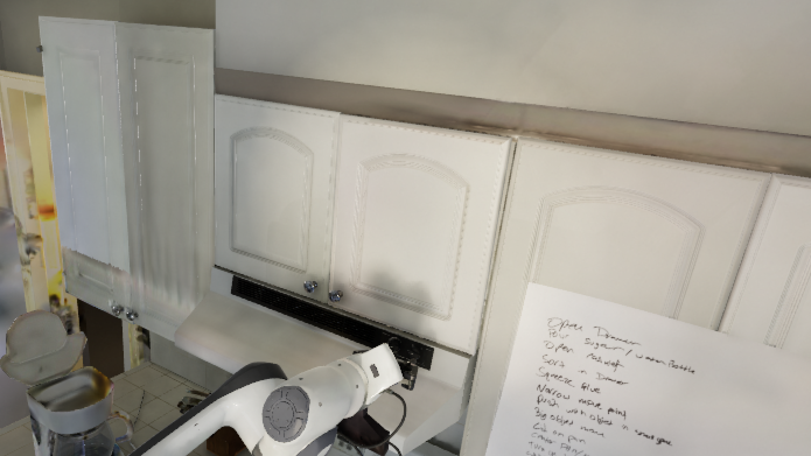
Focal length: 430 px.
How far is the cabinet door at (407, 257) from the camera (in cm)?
93.2
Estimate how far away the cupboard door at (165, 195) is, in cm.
123.2
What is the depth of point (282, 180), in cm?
100.9
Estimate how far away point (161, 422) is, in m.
1.59
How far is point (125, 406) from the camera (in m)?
1.65
